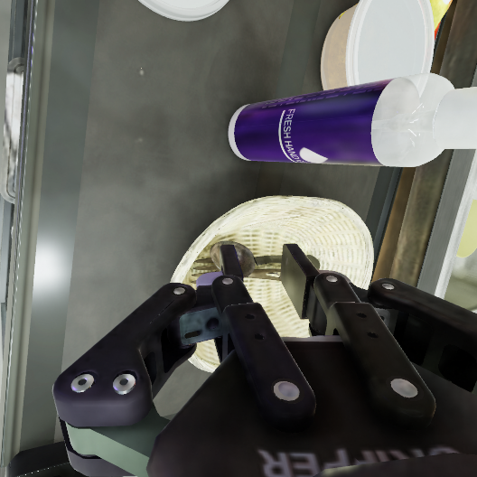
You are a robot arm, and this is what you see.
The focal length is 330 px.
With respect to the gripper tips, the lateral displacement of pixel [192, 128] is 3.3 cm to the left.
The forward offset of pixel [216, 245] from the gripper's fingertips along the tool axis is 10.8 cm.
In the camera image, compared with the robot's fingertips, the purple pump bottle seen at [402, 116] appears higher.
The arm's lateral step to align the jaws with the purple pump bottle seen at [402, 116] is 6.9 cm to the right.
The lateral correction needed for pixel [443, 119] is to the right.
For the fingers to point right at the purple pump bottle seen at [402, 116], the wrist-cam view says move up.
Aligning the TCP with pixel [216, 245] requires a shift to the left.
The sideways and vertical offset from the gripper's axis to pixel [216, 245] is 1.3 cm to the left and 3.6 cm down.
